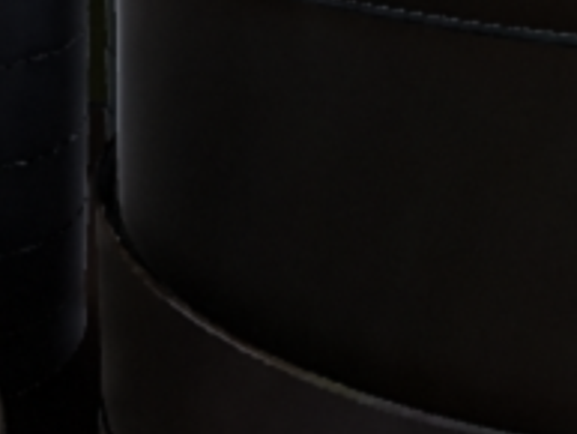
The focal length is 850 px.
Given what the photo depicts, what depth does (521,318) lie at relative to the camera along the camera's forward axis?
110mm

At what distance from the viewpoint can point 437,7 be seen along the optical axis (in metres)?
0.098

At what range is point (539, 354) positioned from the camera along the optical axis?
4.42 inches

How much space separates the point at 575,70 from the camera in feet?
0.313

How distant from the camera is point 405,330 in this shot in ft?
0.378

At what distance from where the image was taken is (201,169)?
125 millimetres

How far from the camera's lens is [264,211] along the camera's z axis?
0.389 feet

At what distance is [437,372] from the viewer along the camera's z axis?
0.382 feet
